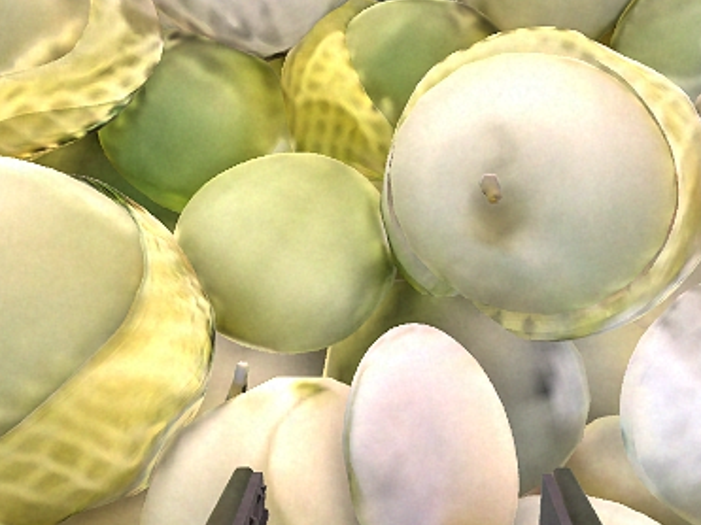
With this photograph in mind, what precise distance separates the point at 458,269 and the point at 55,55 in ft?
0.522

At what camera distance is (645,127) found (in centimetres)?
21.0

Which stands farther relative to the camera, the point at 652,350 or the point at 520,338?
the point at 520,338

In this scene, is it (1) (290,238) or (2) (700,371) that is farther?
(1) (290,238)

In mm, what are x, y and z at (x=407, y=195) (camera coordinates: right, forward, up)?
(17, 221, 20)

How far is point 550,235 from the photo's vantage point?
196 millimetres

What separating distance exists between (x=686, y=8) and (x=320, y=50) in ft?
0.439

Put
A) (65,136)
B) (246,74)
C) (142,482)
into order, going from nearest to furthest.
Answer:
1. (142,482)
2. (65,136)
3. (246,74)

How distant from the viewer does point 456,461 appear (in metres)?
0.181

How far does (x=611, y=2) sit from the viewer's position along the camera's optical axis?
0.275m

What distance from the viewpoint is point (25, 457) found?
0.192m

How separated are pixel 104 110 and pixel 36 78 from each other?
0.074ft

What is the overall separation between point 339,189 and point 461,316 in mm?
58

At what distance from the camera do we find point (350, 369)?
0.240 meters

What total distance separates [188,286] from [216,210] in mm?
26

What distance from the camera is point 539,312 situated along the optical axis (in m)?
0.224

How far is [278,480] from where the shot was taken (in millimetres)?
189

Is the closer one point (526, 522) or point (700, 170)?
point (526, 522)

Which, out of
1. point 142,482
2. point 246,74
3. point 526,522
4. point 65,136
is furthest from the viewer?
point 246,74

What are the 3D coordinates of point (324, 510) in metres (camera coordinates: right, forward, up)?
(-0.007, 0.188, -0.066)

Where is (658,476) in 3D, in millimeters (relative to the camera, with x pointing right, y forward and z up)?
(88, 197, -61)

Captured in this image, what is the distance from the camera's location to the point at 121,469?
202 millimetres

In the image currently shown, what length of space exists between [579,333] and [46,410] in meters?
0.153
